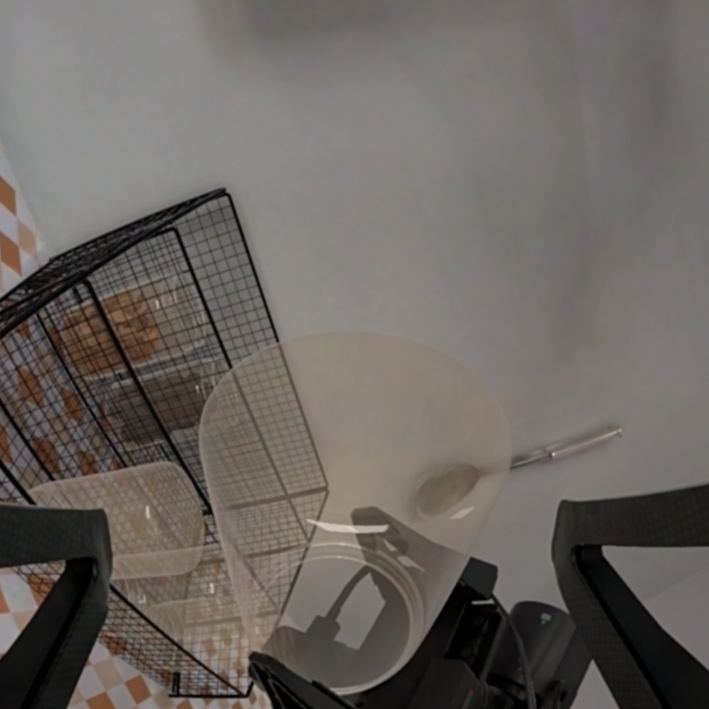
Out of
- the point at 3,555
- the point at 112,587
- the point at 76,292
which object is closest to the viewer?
the point at 3,555

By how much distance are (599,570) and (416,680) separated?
0.151 metres

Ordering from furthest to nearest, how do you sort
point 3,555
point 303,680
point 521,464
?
point 521,464, point 303,680, point 3,555

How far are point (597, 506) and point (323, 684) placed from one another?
0.120m

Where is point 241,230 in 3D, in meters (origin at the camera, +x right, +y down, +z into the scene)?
(-0.110, -0.122, 0.419)

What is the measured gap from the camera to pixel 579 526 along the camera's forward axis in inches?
3.03

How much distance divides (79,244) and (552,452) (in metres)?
0.737

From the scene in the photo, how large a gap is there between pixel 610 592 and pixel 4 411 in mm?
379

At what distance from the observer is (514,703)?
216 mm

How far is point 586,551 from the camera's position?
0.078 meters

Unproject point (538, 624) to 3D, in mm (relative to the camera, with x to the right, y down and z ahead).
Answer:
(124, 172, 237)

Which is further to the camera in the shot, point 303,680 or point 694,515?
point 303,680

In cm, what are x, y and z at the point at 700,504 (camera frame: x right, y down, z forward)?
(5.0, 2.1, 4.8)

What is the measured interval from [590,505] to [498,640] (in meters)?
0.167

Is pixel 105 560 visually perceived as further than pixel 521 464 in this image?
No

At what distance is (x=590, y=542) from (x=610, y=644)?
20 millimetres

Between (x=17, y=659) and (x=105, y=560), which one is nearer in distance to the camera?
(x=17, y=659)

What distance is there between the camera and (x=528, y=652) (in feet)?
0.731

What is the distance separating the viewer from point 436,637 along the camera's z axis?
194 millimetres

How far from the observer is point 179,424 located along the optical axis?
1.359ft

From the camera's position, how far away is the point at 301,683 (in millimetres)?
127

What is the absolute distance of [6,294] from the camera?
0.297m

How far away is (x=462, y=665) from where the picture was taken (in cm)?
16.4
